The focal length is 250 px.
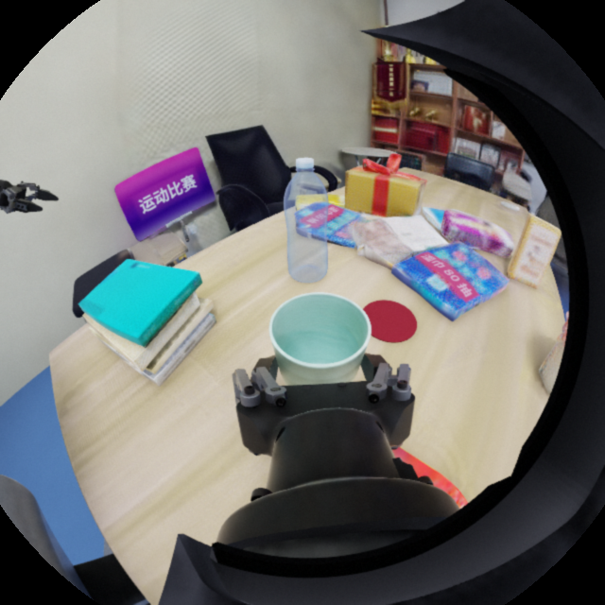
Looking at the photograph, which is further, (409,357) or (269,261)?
(269,261)

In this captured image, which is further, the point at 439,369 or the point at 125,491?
the point at 439,369

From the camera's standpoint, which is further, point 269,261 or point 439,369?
point 269,261

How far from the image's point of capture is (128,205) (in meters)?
1.164

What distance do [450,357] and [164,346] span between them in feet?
1.323

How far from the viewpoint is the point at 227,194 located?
1.332 m

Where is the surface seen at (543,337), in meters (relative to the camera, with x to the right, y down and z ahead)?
(0.456, 0.065, 0.316)

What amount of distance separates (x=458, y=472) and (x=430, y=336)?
0.205 meters

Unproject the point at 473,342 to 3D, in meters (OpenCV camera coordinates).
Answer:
(0.269, 0.063, 0.329)

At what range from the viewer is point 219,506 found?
0.610ft

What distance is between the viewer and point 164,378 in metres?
0.299

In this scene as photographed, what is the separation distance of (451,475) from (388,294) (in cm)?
30.6

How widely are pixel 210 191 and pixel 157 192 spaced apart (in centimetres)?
37.6

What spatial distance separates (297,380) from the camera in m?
0.189

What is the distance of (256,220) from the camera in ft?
4.703

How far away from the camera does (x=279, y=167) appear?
1520 mm

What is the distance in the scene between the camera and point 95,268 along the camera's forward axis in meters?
1.038

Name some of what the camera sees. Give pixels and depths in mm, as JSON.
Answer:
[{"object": "light green cup", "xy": [332, 333], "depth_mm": 248}, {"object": "purple small package", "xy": [483, 237], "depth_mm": 525}, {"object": "purple sign", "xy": [173, 188], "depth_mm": 1338}, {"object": "translucent plastic bottle", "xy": [313, 224], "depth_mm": 375}, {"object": "blue flat soft pack", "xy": [462, 287], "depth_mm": 386}, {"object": "dark red round coaster", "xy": [390, 320], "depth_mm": 371}]
